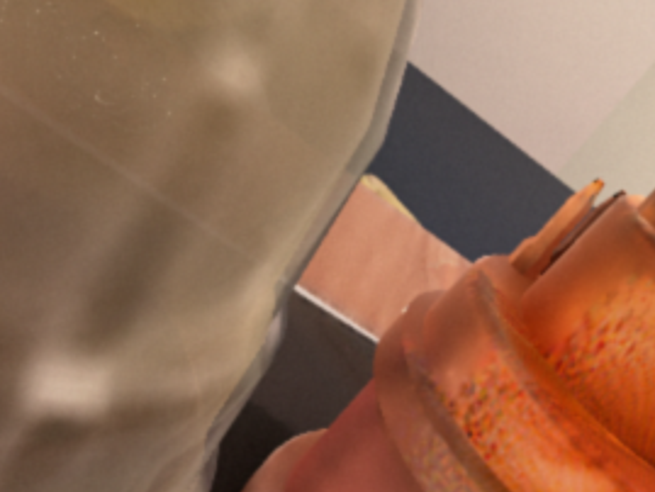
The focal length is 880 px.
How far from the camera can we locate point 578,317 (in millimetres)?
91

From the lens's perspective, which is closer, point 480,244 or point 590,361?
point 590,361

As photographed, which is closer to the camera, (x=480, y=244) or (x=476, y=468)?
(x=476, y=468)

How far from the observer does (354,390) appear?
162 millimetres

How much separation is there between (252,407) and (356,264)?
7.8 centimetres

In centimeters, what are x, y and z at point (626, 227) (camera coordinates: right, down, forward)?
(3.2, -0.2, 9.0)

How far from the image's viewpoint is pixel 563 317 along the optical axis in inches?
3.63

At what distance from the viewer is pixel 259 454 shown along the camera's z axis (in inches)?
5.22

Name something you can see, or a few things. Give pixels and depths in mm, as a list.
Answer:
- orange screwdriver bit holder (600,395): 88 mm

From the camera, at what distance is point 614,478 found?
82mm

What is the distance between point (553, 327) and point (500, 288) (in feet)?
0.033

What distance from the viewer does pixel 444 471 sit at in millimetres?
88

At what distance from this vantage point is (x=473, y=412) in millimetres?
89

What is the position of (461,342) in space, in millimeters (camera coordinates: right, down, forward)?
(14, 10, 93)

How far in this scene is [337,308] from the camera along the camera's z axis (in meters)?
0.190

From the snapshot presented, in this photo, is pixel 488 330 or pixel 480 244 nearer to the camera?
pixel 488 330

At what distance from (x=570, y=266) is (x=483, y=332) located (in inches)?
0.53

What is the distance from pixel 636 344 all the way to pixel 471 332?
0.017 meters
